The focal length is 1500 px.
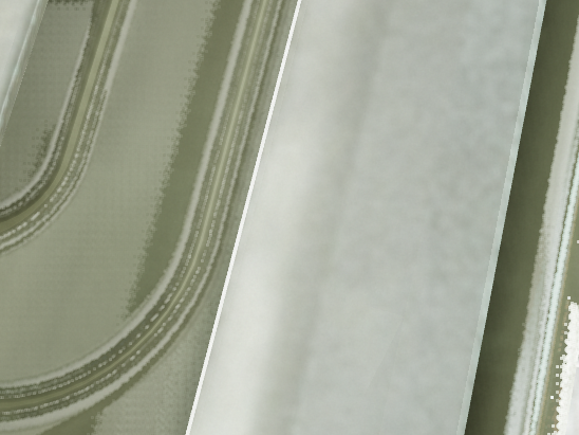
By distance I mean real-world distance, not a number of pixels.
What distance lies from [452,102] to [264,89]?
0.171 feet

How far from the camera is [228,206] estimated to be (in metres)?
0.238

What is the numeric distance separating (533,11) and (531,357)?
0.049m

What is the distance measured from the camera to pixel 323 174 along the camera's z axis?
19.8 cm

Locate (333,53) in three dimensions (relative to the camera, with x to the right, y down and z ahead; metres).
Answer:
(0.006, -0.022, 0.205)

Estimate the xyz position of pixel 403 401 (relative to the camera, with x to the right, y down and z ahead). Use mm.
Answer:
(14, 23, 186)

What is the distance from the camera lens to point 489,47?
205mm

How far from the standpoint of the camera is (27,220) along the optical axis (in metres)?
0.260

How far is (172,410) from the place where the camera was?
226 millimetres

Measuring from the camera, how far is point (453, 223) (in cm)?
19.5

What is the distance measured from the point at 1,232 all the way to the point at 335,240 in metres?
0.089

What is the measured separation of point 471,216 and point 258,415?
39 mm

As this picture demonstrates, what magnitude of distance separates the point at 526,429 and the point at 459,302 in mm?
31

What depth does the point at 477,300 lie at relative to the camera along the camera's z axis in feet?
0.633

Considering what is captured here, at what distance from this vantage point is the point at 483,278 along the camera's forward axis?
0.194 metres

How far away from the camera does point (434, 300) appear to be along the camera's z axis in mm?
191

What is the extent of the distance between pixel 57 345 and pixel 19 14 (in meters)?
0.057

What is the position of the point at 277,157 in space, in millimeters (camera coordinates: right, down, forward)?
(-2, -8, 200)
